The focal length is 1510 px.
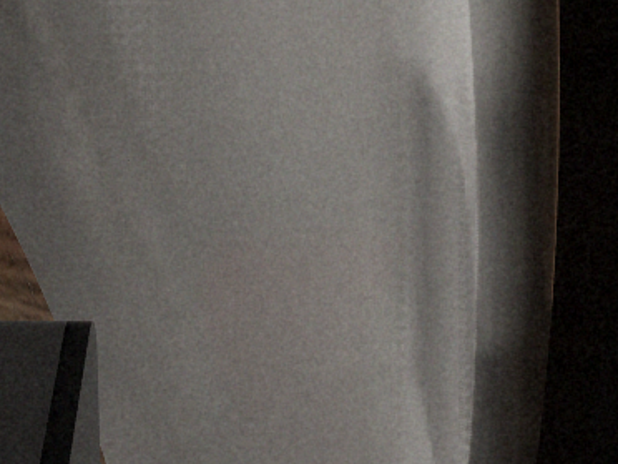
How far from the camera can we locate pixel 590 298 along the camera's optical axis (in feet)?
0.502

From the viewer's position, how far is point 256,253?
0.527 feet

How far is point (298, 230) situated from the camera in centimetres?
14.4

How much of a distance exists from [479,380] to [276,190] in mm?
80

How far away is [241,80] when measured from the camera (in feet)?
0.496

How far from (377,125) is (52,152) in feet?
0.430

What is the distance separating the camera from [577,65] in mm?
140

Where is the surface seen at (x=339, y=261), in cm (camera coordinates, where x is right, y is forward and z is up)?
(0.3, 13.2, -0.3)

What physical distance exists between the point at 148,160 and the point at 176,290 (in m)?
0.018

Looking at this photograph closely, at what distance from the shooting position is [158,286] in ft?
0.676

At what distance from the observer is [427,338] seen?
0.346ft

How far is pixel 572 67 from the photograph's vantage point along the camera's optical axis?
0.460ft

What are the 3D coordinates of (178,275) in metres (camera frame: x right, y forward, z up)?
(-0.017, 0.197, -0.006)

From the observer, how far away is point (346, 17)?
0.116 m

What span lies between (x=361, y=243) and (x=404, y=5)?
1.15 inches

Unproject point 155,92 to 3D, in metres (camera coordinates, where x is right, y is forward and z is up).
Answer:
(-0.019, 0.191, 0.018)
